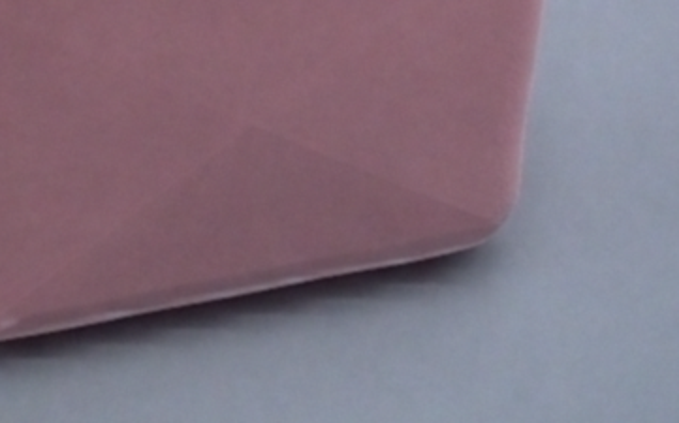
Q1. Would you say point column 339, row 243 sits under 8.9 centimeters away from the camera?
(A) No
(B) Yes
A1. A

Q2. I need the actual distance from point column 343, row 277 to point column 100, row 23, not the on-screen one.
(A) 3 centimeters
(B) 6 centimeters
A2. B

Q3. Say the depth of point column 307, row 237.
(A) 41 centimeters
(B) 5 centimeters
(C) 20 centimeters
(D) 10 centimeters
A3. C

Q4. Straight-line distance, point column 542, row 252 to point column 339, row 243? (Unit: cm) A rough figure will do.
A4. 3 centimeters

